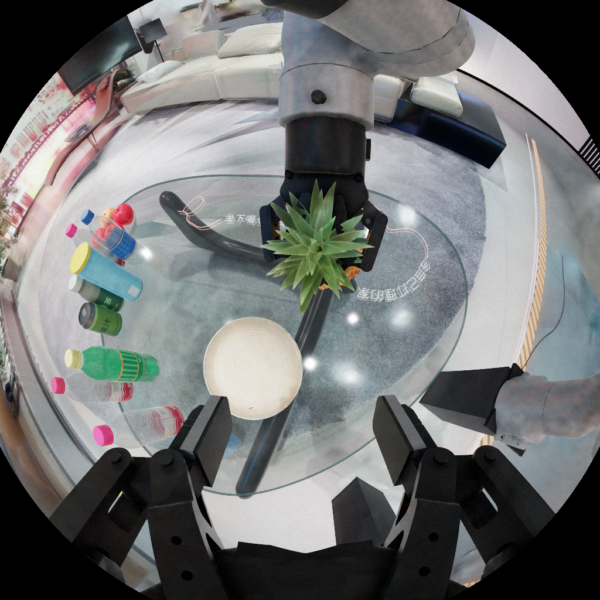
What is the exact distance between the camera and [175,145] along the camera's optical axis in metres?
1.292

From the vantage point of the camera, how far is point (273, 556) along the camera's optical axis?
0.090ft

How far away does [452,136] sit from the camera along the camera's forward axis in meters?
0.969

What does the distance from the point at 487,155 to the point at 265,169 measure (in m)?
1.423

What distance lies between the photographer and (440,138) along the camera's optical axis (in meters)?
1.036

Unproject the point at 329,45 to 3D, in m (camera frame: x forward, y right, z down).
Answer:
(0.100, 0.023, -0.201)

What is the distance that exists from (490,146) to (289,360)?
1665 millimetres

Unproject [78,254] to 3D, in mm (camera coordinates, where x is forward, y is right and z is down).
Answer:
(312, -457, -94)

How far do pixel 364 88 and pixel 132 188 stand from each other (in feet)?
5.767

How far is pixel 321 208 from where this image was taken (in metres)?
0.177

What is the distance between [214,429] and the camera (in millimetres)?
75

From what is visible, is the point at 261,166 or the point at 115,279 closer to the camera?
the point at 115,279

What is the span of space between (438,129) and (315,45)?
1510mm

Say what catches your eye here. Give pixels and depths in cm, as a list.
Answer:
- empty bottle (107,231): 37.0 cm
- cream plate (255,386): 41.0 cm
- green soda bottle (108,369): 27.5 cm
- orange pineapple (320,249): 19.8 cm
- blue chips can (96,272): 34.4 cm
- water bottle (140,426): 25.5 cm

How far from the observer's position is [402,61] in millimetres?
91

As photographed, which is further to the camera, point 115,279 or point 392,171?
point 392,171

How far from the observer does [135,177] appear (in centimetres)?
123.5

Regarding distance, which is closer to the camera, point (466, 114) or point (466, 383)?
point (466, 383)
